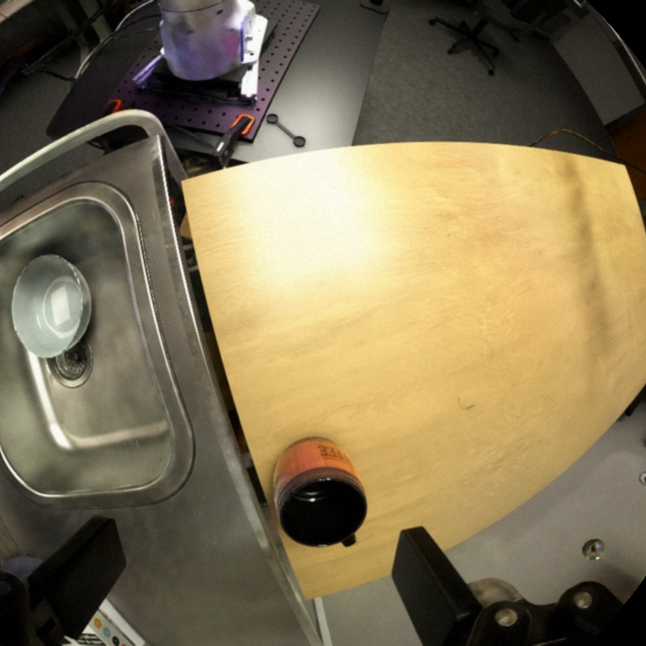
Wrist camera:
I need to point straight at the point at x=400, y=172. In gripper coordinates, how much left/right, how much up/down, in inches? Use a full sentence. Move the gripper 6.6 inches to the right and 11.0 inches up.
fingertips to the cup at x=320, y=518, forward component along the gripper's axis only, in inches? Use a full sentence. The axial distance from the jaws to the cup at x=320, y=518 is 8.7 inches.
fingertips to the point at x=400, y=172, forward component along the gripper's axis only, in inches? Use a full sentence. The axial distance from the jaws to the point at x=400, y=172 is 10.5 inches.
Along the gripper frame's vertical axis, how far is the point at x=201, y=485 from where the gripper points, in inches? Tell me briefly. The gripper should go 5.2 inches down.
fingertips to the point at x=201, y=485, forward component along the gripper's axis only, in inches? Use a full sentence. The axial distance from the jaws to the point at x=201, y=485 is 10.6 inches.
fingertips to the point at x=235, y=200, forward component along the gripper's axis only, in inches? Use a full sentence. The axial distance from the jaws to the point at x=235, y=200 is 10.0 inches.
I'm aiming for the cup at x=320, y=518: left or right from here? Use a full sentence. With respect to the fingers, the cup at x=320, y=518 is located on the right.
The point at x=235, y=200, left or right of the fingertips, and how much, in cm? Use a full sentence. The horizontal offset in the image from the tool tip to the point at x=235, y=200 is 4.8 centimeters to the left.
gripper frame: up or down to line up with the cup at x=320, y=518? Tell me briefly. The gripper should go down.
